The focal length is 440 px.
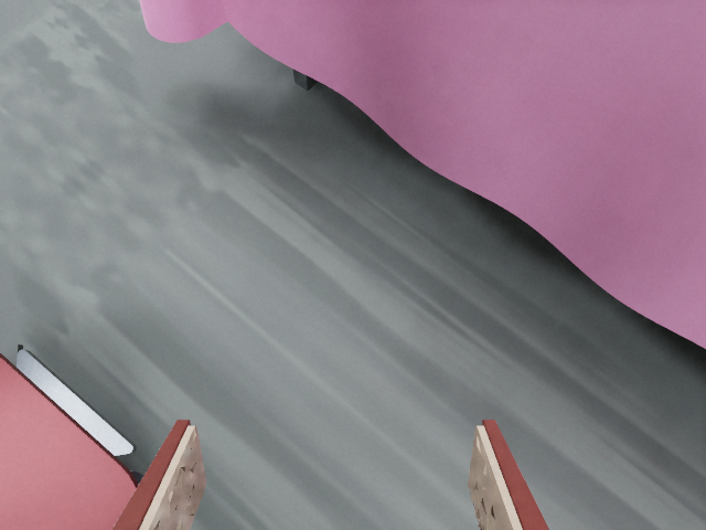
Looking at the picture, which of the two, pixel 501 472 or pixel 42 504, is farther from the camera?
pixel 42 504

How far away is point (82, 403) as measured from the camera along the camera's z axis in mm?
566

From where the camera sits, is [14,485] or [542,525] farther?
[14,485]

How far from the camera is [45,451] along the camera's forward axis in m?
0.482

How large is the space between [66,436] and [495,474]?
538 mm

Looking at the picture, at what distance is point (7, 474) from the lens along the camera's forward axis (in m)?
0.474

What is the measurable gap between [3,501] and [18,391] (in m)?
0.113

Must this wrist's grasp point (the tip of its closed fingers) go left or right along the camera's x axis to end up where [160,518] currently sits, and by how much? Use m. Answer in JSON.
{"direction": "left", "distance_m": 0.038}

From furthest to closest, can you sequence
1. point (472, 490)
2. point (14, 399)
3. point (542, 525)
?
1. point (14, 399)
2. point (472, 490)
3. point (542, 525)

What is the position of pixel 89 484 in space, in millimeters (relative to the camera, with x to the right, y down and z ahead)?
(-283, 235, 473)

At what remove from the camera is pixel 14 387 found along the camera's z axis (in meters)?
0.503

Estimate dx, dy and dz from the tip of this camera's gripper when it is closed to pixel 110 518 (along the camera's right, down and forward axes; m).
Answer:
(-0.250, 0.213, 0.339)

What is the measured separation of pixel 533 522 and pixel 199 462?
85 mm

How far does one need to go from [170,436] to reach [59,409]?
0.493 meters

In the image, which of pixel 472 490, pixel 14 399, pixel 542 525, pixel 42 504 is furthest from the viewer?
pixel 14 399

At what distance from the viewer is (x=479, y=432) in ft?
0.384

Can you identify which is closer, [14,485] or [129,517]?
[129,517]

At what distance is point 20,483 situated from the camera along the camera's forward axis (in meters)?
0.472

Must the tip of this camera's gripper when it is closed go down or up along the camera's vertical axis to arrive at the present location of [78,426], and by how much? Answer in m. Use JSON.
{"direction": "down", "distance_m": 0.128}

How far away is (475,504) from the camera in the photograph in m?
0.118

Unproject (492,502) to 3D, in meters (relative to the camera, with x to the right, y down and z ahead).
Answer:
(0.033, 0.056, 0.103)

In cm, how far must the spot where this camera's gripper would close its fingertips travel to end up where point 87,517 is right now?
48.5

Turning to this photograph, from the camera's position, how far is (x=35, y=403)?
0.498 meters

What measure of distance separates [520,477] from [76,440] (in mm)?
535

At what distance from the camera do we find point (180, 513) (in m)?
0.108

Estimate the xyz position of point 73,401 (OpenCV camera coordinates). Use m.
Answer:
(-0.360, 0.175, 0.567)
